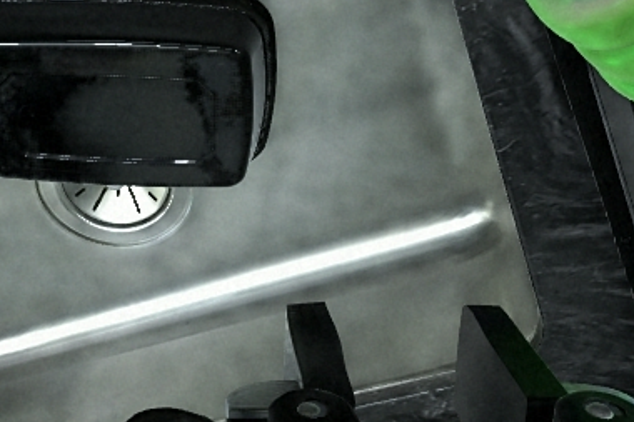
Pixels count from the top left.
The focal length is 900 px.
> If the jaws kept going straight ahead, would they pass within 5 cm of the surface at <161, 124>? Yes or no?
no
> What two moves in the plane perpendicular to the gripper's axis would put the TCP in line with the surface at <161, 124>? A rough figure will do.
left 6 cm, down 4 cm
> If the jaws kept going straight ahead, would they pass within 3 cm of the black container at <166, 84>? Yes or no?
no
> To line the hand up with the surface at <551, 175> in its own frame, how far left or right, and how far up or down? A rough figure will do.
right 14 cm, down 5 cm
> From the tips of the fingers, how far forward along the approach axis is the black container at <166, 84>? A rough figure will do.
~41 cm
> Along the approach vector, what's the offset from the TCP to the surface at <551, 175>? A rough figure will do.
~30 cm
